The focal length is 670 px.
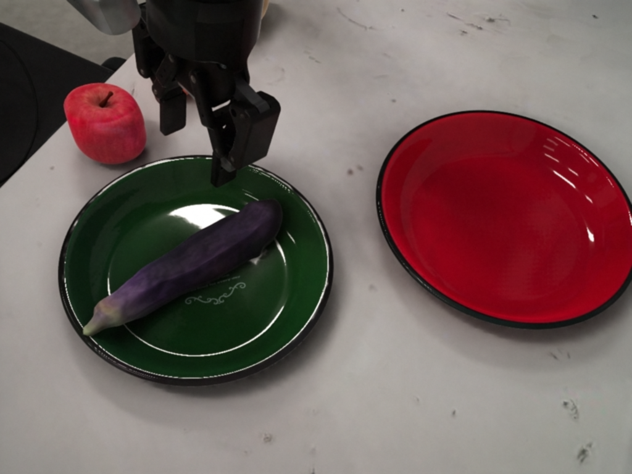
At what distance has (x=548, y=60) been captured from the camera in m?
0.79

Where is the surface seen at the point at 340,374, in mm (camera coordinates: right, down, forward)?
(20, 112, 547)

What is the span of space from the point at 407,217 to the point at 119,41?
1119 mm

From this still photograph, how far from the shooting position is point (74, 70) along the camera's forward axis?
128.6 cm

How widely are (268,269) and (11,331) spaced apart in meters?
0.22

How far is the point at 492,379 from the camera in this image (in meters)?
0.56

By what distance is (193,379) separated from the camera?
501 millimetres

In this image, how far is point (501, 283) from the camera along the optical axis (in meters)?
0.61

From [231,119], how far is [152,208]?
0.17 m

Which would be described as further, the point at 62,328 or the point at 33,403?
the point at 62,328

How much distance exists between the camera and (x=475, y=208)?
65.3 centimetres

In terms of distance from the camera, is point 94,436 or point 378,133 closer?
point 94,436

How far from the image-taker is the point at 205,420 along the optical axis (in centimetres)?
51.6

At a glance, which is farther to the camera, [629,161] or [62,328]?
[629,161]

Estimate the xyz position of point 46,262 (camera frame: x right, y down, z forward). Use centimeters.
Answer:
(-23.2, 2.2, 57.9)

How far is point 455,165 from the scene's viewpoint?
68.1cm

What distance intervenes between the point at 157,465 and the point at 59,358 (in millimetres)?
119
